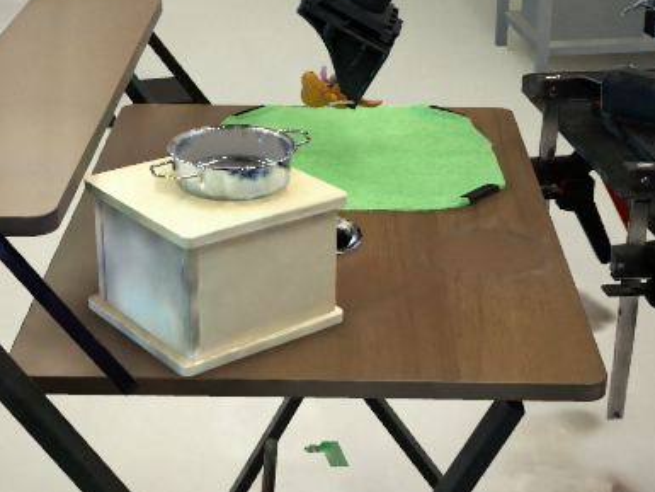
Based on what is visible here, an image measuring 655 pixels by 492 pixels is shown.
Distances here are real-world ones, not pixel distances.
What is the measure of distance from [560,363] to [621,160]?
360 millimetres

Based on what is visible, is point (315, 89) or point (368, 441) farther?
point (368, 441)

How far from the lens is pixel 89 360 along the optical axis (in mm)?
1018

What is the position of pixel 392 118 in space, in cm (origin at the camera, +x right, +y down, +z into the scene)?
(7.2, -14.2, 151.6)

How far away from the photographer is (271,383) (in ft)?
3.268

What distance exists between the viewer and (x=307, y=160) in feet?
4.576

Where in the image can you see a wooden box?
(247, 298)

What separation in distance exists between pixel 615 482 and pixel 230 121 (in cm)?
97.0

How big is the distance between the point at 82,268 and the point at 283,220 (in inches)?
9.67

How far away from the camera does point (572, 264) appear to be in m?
2.812

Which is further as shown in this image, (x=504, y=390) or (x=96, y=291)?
(x=96, y=291)

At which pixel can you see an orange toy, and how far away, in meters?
(312, 97), 1.371 meters

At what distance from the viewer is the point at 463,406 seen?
2.312 metres

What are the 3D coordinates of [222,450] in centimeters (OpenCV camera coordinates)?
(-16.9, 32.7, 218.7)

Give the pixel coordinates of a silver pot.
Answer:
(227, 147)

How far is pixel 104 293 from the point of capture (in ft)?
3.553

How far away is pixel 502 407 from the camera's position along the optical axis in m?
1.011

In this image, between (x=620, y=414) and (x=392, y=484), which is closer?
(x=620, y=414)

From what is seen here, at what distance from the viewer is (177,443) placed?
7.230 feet

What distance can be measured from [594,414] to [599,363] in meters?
1.308
